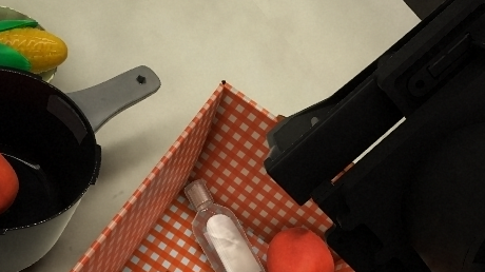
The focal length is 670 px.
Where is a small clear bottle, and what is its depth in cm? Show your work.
Location: (224, 241)
Edge pixels: (210, 264), (249, 243)
Size in pixels = √((249 − 210)² + (264 − 243)²) = 44 px
Actual size ≈ 3.3 cm
Depth = focal length × actual size ÷ size in pixels = 670 × 3.3 ÷ 44 = 50.2 cm
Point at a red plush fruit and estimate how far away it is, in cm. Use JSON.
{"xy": [298, 271], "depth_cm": 46.7}
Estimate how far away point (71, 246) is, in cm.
46.4
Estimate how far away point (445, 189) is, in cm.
20.8
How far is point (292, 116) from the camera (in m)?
0.312
